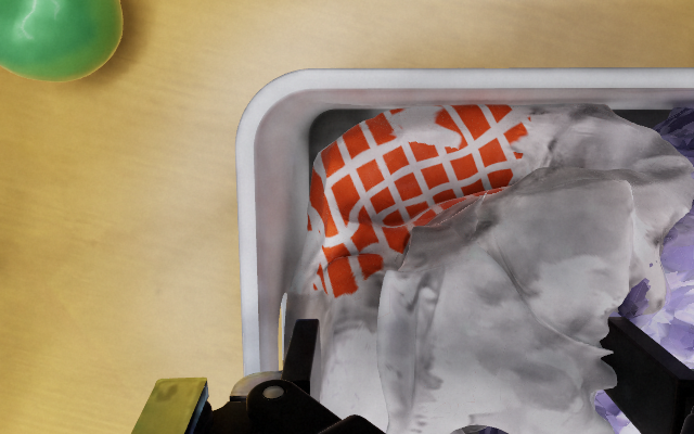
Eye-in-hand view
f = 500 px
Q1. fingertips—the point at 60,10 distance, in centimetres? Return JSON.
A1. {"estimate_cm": 24}

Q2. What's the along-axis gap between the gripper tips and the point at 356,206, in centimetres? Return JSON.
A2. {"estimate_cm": 6}

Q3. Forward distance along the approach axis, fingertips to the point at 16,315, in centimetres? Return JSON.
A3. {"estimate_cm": 17}

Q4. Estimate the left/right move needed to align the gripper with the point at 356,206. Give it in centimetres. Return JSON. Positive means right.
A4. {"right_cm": -3}

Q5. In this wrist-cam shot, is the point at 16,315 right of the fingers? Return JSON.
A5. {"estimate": false}

